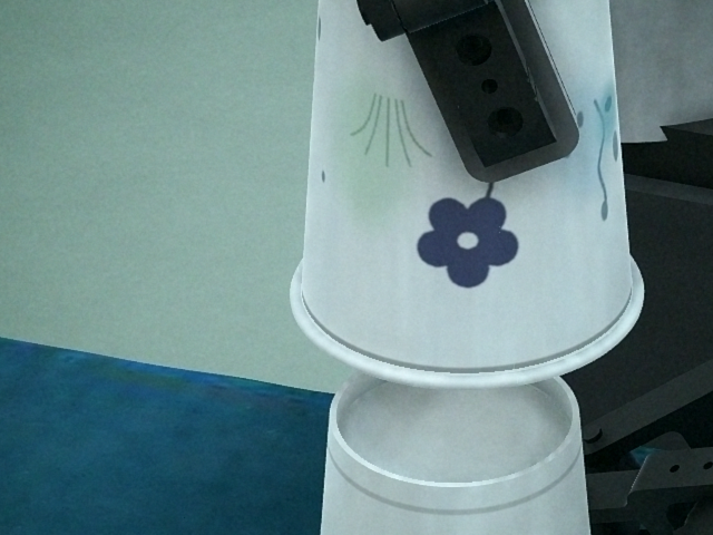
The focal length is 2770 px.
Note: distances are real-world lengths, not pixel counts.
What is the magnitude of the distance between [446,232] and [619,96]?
0.38 meters

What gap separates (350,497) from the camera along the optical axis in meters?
0.57

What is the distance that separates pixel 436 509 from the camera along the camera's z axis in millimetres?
563

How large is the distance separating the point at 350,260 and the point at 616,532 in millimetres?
141

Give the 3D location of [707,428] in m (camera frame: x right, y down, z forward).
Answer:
(0.083, 0.038, 0.655)

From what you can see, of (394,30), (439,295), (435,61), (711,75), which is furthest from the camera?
(711,75)

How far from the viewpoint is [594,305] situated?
1.781ft

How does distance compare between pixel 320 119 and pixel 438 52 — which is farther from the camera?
pixel 320 119

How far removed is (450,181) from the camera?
52.0 centimetres

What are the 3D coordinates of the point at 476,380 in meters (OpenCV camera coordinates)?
(0.023, 0.022, 0.536)

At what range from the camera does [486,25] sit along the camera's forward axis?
19.17 inches

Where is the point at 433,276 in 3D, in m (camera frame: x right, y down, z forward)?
(0.015, 0.002, 0.529)

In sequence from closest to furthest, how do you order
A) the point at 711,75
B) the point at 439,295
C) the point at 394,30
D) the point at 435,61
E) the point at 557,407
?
the point at 394,30, the point at 435,61, the point at 439,295, the point at 557,407, the point at 711,75

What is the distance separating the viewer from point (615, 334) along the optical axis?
0.55 m

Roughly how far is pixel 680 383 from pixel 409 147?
0.16 meters

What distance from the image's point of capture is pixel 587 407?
955 mm

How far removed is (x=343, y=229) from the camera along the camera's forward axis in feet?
1.76

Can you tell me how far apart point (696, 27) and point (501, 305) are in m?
0.38

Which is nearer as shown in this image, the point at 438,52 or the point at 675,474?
the point at 438,52

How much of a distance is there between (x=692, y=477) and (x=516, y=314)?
0.10m

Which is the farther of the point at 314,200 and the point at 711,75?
the point at 711,75

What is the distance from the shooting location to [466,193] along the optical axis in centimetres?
52.1

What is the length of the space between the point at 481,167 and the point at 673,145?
1.306 feet
